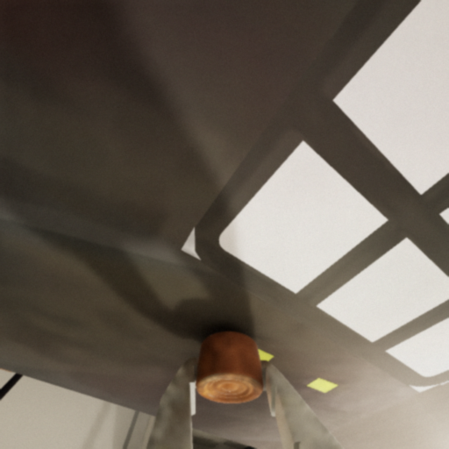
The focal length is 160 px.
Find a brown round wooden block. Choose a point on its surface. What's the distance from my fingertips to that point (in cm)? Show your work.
Where the fingertips would meet: at (233, 362), depth ≈ 9.2 cm
Brown round wooden block: at (235, 367), depth ≈ 7.2 cm
Ahead = object depth - fingertip depth = 7.2 - 9.2 = -2.0 cm
Right of the fingertips ≈ 0.0 cm
Down from the fingertips ≈ -1.5 cm
Total distance = √(ahead² + right² + down²) = √((-2.0)² + 0.0² + (-1.5)²) = 2.5 cm
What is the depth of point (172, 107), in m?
0.053
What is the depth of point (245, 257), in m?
0.075
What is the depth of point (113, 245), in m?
0.074
